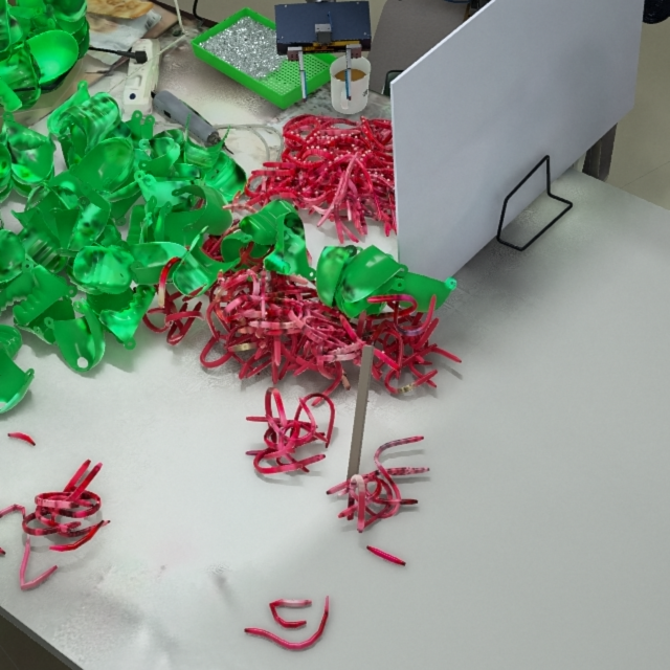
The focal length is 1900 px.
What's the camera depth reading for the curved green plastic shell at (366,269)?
2.84 metres.
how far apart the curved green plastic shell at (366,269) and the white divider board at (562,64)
0.52 metres.
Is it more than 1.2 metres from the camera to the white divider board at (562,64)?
Yes.
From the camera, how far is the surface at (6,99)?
3.26 metres.
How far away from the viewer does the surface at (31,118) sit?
3.40 metres.
